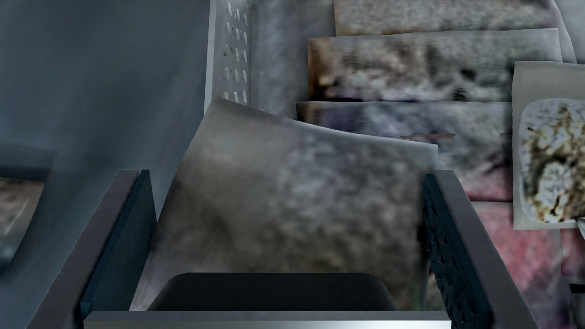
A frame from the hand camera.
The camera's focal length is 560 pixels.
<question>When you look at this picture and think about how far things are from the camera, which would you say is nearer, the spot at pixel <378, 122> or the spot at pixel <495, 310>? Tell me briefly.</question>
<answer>The spot at pixel <495, 310>, I think.</answer>
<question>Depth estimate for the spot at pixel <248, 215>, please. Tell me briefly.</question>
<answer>Somewhere near 159 mm.</answer>
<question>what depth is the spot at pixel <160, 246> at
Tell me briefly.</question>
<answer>Approximately 156 mm.</answer>
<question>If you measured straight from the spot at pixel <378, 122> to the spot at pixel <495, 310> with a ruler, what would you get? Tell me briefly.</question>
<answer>Best guess: 173 mm.</answer>
